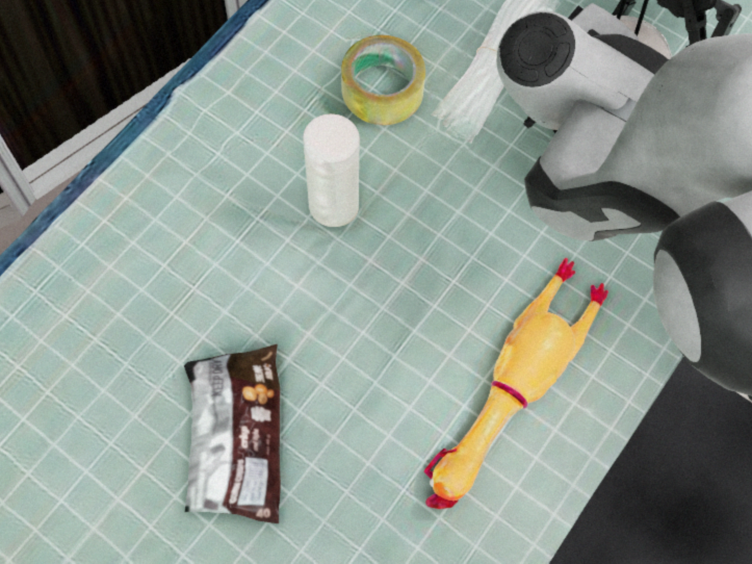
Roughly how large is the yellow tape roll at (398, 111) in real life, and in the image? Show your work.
Real size ≈ 11.4 cm
Edge pixels: (383, 35), (383, 124)
Apparent size = 124 - 35 = 89 px
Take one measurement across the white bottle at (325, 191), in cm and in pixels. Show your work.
Real size ≈ 5.9 cm
Edge pixels: (307, 192), (358, 191)
Apparent size = sqrt((358 - 307)^2 + (192 - 191)^2) = 51 px
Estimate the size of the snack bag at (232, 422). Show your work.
Real size ≈ 17.6 cm
Edge pixels: (232, 353), (232, 513)
Apparent size = 513 - 353 = 160 px
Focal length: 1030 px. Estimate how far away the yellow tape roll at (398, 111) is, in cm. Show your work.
Distance = focal length * real size / apparent size = 1030 * 11.4 / 89 = 131.9 cm
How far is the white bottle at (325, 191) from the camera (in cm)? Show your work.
Distance = focal length * real size / apparent size = 1030 * 5.9 / 51 = 119.2 cm
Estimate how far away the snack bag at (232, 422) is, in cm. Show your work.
Distance = focal length * real size / apparent size = 1030 * 17.6 / 160 = 113.3 cm
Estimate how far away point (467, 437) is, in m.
1.100
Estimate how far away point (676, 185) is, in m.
0.734
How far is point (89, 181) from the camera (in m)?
1.281
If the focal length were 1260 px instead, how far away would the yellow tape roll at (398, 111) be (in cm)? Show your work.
Distance = focal length * real size / apparent size = 1260 * 11.4 / 89 = 161.4 cm
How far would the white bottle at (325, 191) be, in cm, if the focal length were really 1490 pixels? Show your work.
Distance = focal length * real size / apparent size = 1490 * 5.9 / 51 = 172.4 cm
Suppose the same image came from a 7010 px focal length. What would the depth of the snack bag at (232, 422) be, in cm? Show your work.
Distance = focal length * real size / apparent size = 7010 * 17.6 / 160 = 771.1 cm
